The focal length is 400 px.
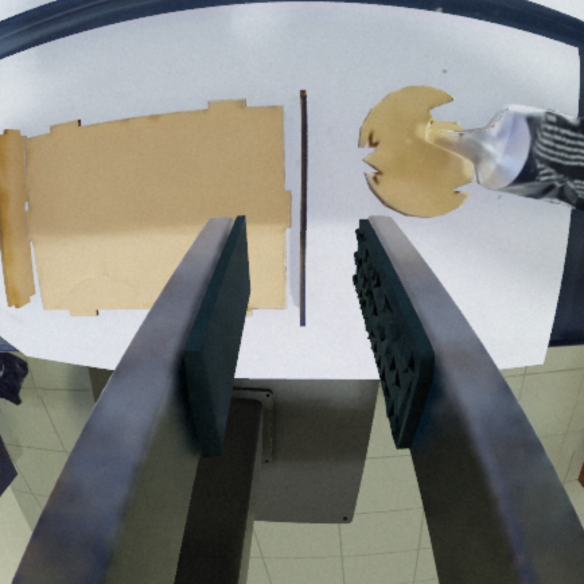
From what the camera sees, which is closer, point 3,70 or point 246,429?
point 3,70

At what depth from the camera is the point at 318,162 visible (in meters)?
0.154

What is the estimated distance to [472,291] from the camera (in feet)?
0.550

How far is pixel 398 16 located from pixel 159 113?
10.7 centimetres

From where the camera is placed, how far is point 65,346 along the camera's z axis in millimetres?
178

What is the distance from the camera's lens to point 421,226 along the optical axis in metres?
0.160

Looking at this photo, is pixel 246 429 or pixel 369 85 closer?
pixel 369 85

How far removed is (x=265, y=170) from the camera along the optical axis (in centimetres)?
15.2

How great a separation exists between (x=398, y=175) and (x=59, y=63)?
15.8 centimetres

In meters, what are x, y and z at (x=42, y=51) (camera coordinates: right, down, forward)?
(-0.113, -0.115, 0.137)

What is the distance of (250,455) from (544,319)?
0.489 metres

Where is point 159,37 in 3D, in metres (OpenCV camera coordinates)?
(-0.054, -0.108, 0.138)

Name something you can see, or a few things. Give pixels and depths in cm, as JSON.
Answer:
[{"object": "round tan wooden disc", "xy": [401, 178], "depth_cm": 15.3}]

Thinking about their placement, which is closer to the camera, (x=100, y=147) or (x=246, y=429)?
(x=100, y=147)

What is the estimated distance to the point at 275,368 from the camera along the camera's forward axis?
17.9 centimetres

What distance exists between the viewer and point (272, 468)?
77.2 centimetres

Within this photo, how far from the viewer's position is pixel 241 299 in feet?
0.273

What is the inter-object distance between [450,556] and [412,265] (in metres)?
0.046
